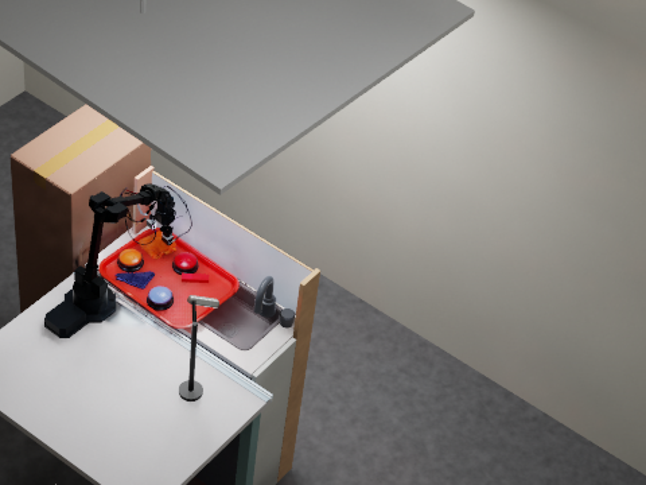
Say the depth of the dark blue folded cloth at (136, 276).
4.48 metres.
Say the depth of the spot at (560, 90).
4.40 metres.
Say the depth of the spot at (486, 177).
4.79 metres.
